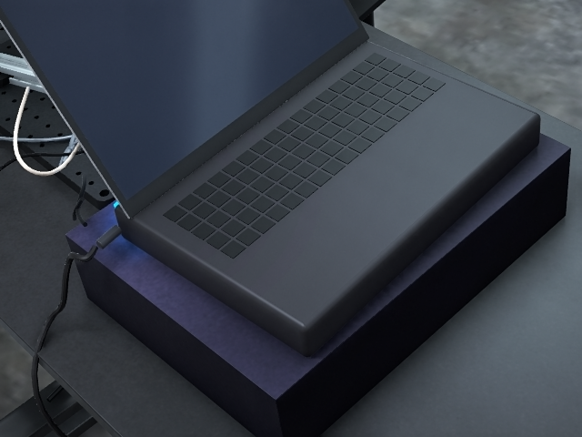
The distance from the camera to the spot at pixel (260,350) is 945 mm.
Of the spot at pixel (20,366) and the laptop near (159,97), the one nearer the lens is the laptop near (159,97).
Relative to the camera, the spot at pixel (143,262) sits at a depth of 1037 mm.
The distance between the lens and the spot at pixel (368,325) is 959 mm.
